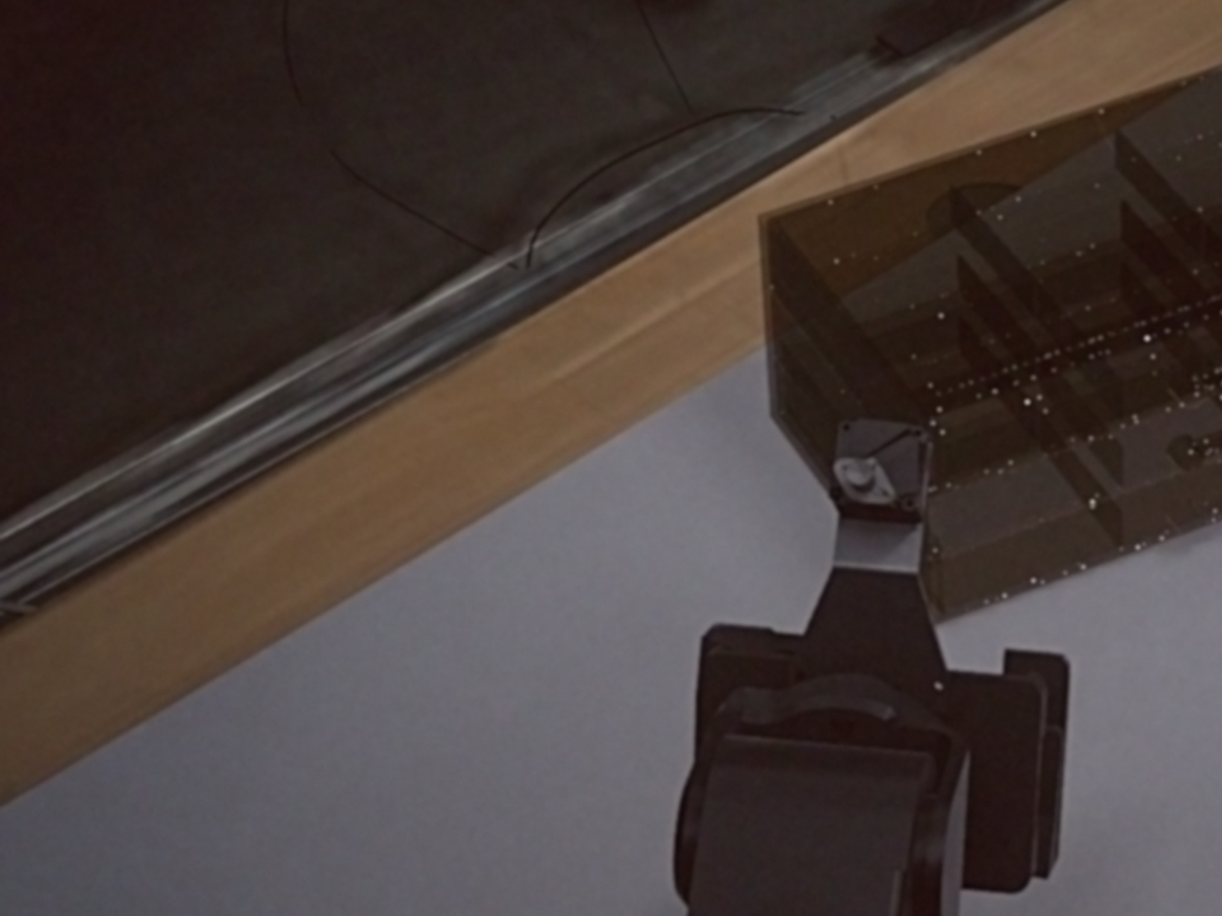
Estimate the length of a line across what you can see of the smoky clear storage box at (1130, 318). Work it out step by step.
Actual span ≈ 17.2 cm
Edge pixels: (1065, 115), (1199, 529)
Span in pixels = √((1199 − 1065)² + (529 − 115)²) = 435 px
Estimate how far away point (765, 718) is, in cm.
118.6
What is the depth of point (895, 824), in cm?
112.9
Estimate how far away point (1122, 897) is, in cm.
143.6
